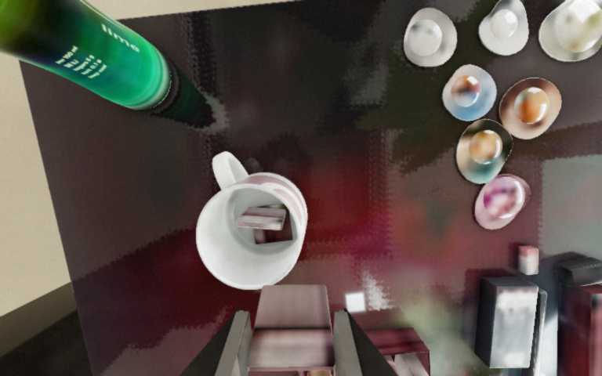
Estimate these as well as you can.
Horizontal and vertical move so the jaws point at the rectangular case seen at (498, 330)?
a) right: 23.8 cm and up: 13.4 cm b) left: 23.8 cm and down: 13.4 cm c) left: 23.8 cm and up: 13.4 cm d) right: 23.8 cm and down: 13.4 cm
d) right: 23.8 cm and down: 13.4 cm
right shift needed to reach the eraser seen at (529, 264)?
a) Yes b) No
a) Yes
What two moves in the plane perpendicular to the gripper's axis would put the TCP in line with the blue white disc seen at (462, 95)?
a) right: 18.8 cm and down: 12.8 cm b) left: 18.8 cm and down: 12.8 cm c) right: 18.8 cm and up: 12.8 cm d) left: 18.8 cm and up: 12.8 cm
c) right: 18.8 cm and up: 12.8 cm
What is the lateral distance, with direction, from the gripper tips to the dark grey block seen at (590, 269)?
a) left: 34.5 cm b) right: 34.5 cm
b) right: 34.5 cm
What's the spacing between the jaw tips and the whitish-grey oval disc seen at (434, 30)?
a) 68.5 cm b) 31.5 cm c) 149.3 cm
b) 31.5 cm
Suppose you drive the end effector forward by 9 cm. Would you still come up short of the blue white disc seen at (462, 95)?
a) Yes b) No
a) Yes
How far is the white mug seen at (220, 231) from the end of the gripper fingers?
a) 13.5 cm b) 67.3 cm c) 23.1 cm d) 39.4 cm
a) 13.5 cm
